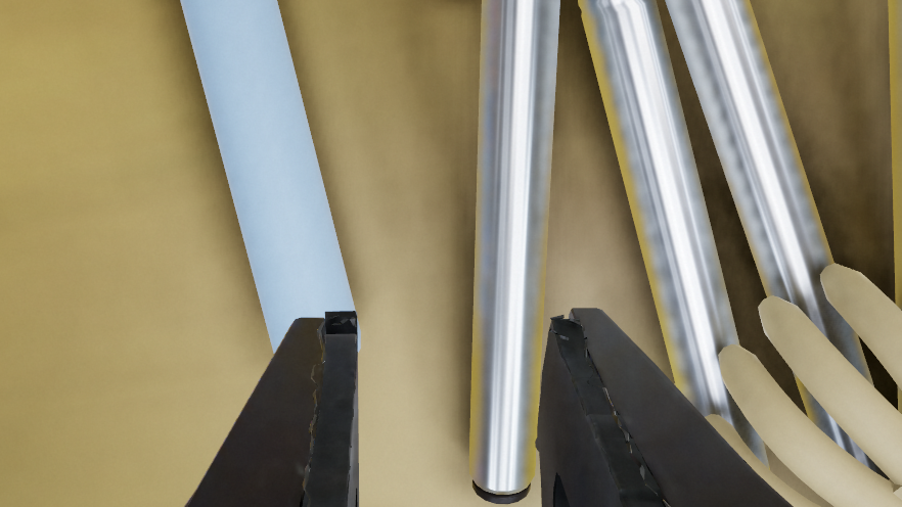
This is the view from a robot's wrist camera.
Q: On which side, left or right, of the fingers is the spot at pixel 707,37? Tell me briefly.
A: For the spot at pixel 707,37, it's right.
Q: Report the distance the spot at pixel 707,37 lies ahead of the fingertips along the gripper's heading. Measure in inches. Tell me briefly.
A: Close to 2.2 inches.
